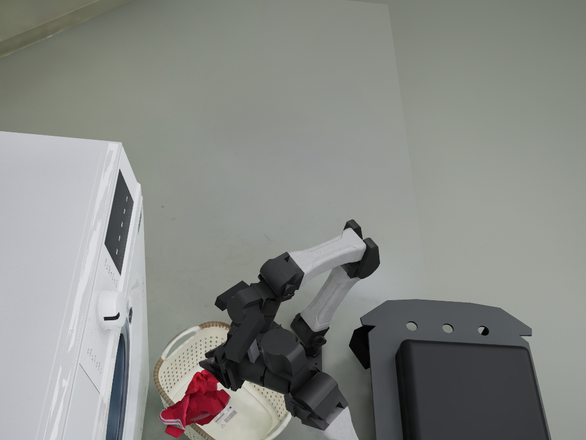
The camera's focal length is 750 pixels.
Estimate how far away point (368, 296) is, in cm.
212.6
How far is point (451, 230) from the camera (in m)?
2.323
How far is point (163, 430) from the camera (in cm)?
180.3
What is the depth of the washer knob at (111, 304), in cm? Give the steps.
Actual span: about 5.3 cm
Edge pixels: (111, 291), (111, 328)
Span in pixels = 328 - 291 = 37 px
Depth = focal length * actual span / span in pixels = 750 * 5.3 / 37 = 107.4 cm
